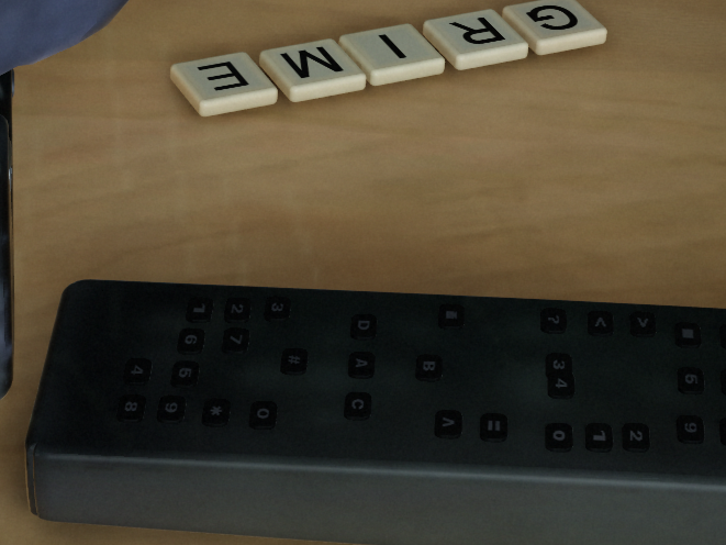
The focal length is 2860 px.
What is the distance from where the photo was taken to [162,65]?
64.2 centimetres

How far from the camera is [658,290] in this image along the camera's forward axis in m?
0.580

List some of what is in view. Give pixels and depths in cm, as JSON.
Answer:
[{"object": "large black remote", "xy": [372, 382], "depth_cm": 50.3}]

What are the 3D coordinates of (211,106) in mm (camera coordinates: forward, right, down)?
(622, -33, -36)

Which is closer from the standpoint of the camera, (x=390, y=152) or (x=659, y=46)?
(x=390, y=152)

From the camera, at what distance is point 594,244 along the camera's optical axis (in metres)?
0.593

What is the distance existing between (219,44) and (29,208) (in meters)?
0.081

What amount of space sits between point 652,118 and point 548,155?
0.031 metres

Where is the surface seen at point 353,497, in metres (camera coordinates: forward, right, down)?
(0.488, -0.002, 0.038)

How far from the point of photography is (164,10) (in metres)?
0.663

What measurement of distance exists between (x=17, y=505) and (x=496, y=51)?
0.627 ft

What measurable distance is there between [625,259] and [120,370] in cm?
13.0

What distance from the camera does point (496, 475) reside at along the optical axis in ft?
1.586

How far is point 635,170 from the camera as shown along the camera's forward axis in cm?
61.8

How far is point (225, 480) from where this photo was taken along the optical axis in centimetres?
48.7

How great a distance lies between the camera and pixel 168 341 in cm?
51.3

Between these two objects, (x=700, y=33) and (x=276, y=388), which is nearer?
(x=276, y=388)

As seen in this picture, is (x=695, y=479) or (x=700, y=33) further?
(x=700, y=33)
